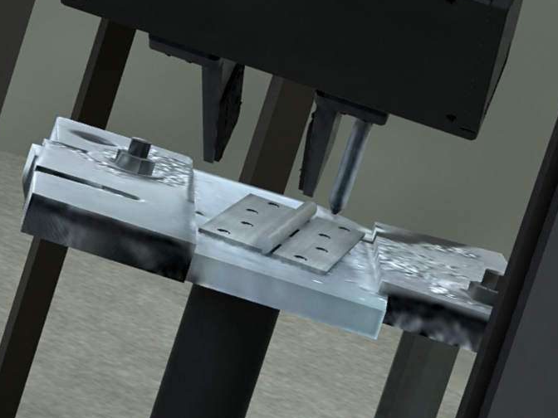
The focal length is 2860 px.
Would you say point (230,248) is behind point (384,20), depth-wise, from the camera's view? Yes
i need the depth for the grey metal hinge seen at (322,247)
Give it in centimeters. 122.9
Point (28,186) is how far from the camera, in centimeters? 120.0
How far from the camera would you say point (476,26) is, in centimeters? 94.2
